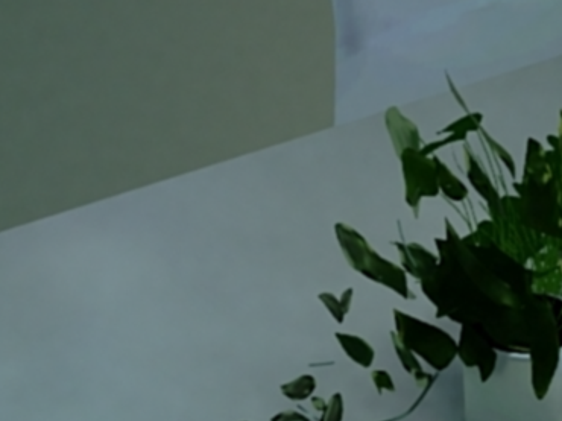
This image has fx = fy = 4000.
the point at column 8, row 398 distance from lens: 4.26 m
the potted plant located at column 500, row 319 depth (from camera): 4.09 m
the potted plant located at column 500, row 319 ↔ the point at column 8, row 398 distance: 0.55 m
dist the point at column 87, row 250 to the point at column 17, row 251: 0.08 m
